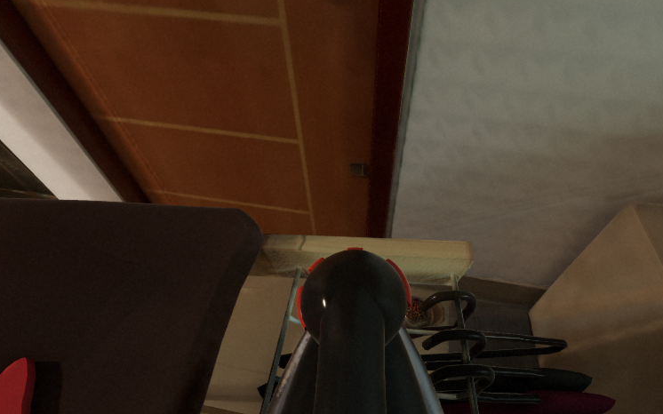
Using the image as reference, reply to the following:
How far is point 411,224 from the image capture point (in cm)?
103.0

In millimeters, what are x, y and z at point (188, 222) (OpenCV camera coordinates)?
(-133, 18, 310)

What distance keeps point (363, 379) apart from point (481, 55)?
73.1 centimetres

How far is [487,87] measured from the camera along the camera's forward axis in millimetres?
679

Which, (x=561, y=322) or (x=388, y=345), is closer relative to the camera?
(x=388, y=345)

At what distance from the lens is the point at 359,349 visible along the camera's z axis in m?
0.097

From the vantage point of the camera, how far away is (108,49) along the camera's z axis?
0.942 m

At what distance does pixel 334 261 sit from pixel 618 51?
2.540 ft

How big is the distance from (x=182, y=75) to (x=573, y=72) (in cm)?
96.2

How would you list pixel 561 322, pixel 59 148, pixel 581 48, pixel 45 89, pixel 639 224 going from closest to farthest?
pixel 581 48 → pixel 639 224 → pixel 561 322 → pixel 45 89 → pixel 59 148

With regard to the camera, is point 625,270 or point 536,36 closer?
point 536,36

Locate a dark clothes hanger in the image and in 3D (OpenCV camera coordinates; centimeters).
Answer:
[559, 344], at (30.5, 18.4, 35.9)

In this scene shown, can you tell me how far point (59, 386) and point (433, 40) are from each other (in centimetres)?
75.0

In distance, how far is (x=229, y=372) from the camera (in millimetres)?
1085

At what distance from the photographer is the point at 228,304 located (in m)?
0.253

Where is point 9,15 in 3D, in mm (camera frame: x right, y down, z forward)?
(-802, -471, 927)

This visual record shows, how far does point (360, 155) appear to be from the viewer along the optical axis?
0.956 m

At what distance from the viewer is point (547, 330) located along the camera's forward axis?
0.939m
